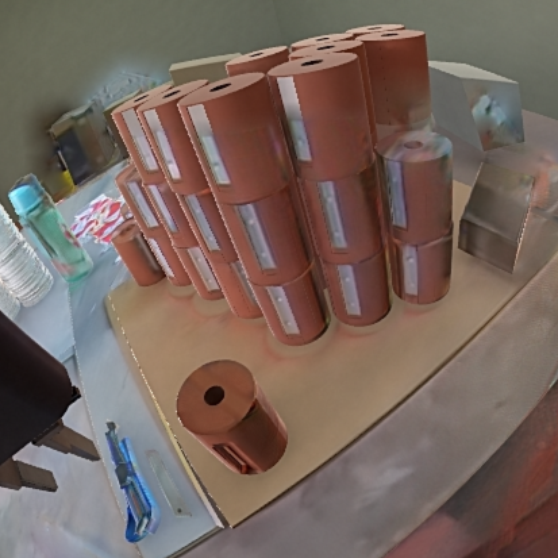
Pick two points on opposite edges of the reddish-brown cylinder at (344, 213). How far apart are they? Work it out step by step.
Real size ≈ 7.6 cm
Edge pixels: (308, 222), (381, 204)
Size in pixels = √((381 - 308)² + (222 - 204)²) = 75 px
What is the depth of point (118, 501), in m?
0.346
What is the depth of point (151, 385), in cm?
45.5
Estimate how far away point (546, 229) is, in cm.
52.6
